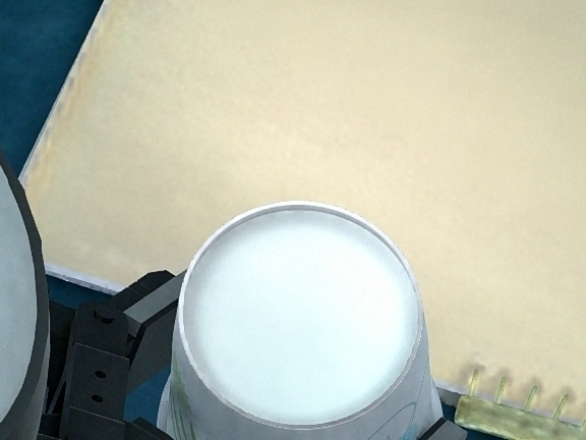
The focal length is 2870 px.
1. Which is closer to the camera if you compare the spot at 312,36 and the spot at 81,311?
The spot at 81,311
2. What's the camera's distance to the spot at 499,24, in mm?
~860 mm
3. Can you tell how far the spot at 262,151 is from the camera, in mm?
~850 mm
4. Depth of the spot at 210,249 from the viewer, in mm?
~623 mm
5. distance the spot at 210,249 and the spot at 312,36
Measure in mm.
~248 mm
